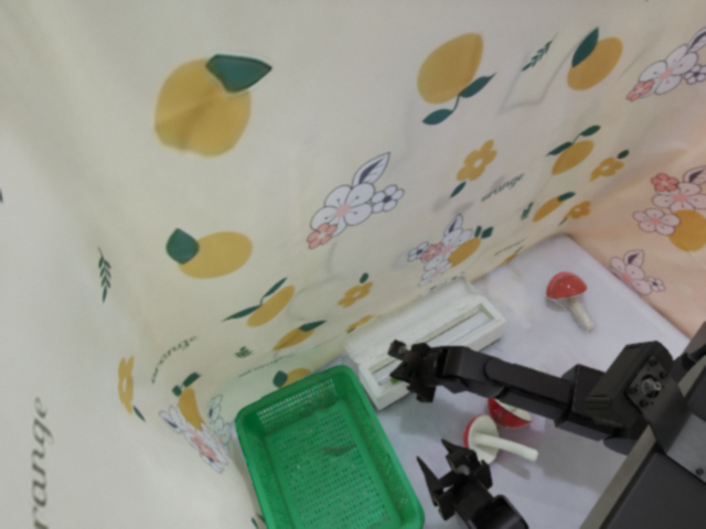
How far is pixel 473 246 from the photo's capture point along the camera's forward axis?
3.384ft

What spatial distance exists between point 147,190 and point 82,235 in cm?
6.8

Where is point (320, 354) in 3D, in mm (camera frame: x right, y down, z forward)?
(-74, 205, 1157)

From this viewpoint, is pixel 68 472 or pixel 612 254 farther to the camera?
pixel 612 254

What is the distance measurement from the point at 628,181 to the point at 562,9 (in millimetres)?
611

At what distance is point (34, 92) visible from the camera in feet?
1.23

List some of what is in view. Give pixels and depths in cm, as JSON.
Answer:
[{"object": "wrapped red mushroom", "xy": [568, 289], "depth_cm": 118.0}, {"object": "green basket", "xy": [343, 377], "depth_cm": 108.1}]

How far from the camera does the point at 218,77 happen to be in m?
0.42

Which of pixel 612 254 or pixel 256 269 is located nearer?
pixel 256 269

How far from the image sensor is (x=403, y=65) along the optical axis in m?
0.53

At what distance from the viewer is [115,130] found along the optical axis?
0.41m

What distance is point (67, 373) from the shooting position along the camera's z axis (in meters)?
0.38

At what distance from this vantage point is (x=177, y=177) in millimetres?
467

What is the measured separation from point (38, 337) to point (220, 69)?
0.25 m

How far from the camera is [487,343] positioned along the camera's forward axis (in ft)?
3.86

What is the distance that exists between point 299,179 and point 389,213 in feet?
0.68

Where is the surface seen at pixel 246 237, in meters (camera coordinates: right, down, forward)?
(-0.119, -0.030, 0.570)

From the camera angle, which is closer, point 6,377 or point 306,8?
point 6,377
